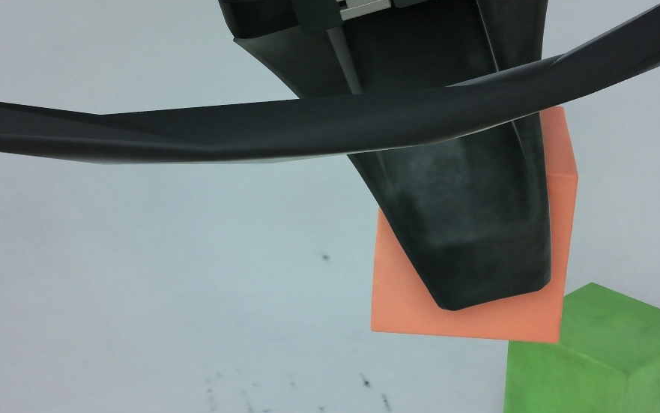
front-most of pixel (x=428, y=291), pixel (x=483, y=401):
pixel (x=428, y=291)
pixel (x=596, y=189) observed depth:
55.3 cm
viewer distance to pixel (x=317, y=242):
51.4 cm
